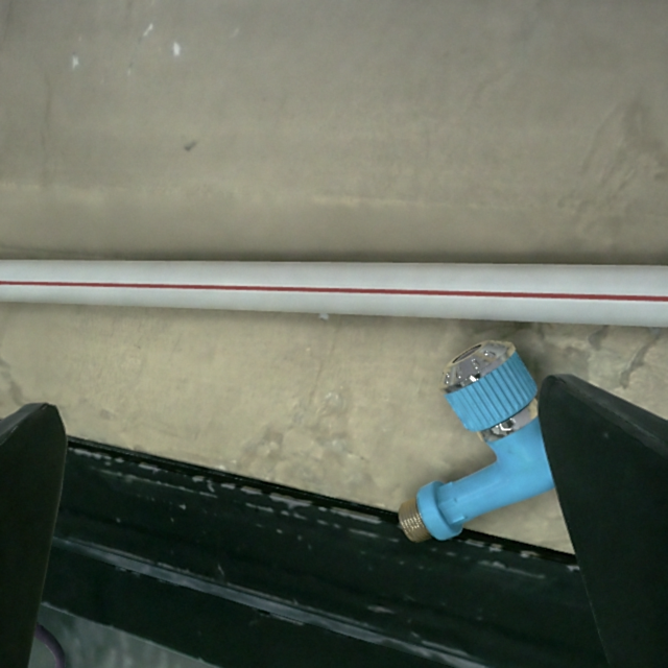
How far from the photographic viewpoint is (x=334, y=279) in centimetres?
38.1

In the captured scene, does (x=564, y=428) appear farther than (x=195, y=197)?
No

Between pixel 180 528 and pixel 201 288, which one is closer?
pixel 201 288

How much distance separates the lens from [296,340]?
423mm

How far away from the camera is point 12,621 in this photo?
12.3 centimetres

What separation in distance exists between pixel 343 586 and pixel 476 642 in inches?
2.91

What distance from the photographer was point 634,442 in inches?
4.37

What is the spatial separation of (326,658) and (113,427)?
18.4 cm

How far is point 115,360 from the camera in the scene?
0.478m

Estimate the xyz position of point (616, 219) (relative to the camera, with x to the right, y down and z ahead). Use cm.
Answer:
(12.3, -5.0, 34.7)

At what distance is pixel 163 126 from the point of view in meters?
0.441

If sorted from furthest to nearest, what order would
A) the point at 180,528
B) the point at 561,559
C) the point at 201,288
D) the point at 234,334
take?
the point at 180,528 > the point at 234,334 > the point at 201,288 > the point at 561,559

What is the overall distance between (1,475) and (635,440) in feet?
0.305

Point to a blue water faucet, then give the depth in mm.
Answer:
(479, 402), 344 mm

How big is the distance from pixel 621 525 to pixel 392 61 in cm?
30.7

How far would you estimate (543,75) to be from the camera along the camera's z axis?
1.155 ft

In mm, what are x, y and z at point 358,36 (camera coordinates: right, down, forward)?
(12, -144, 386)

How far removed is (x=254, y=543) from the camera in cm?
44.6
